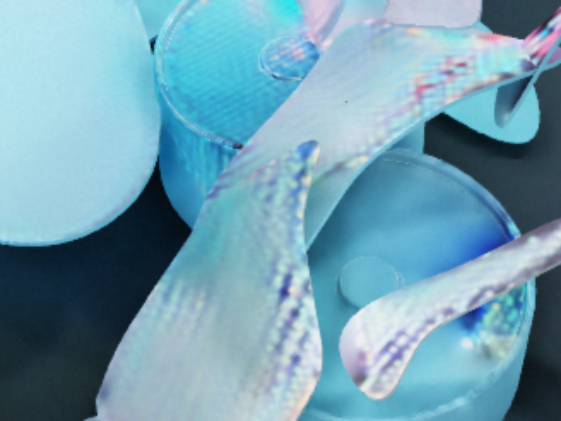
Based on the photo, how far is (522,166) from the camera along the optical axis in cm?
57.5

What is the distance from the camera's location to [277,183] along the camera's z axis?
0.50 metres

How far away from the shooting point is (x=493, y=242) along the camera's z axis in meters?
0.53

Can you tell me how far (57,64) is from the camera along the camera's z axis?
0.56 meters

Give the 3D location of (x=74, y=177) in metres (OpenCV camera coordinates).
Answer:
(-0.044, -0.007, 0.532)

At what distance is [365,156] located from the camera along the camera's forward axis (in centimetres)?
51.2

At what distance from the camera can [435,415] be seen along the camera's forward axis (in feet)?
1.64

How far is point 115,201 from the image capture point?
0.53 m

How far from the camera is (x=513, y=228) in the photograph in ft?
1.72

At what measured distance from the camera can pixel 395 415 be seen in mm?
501
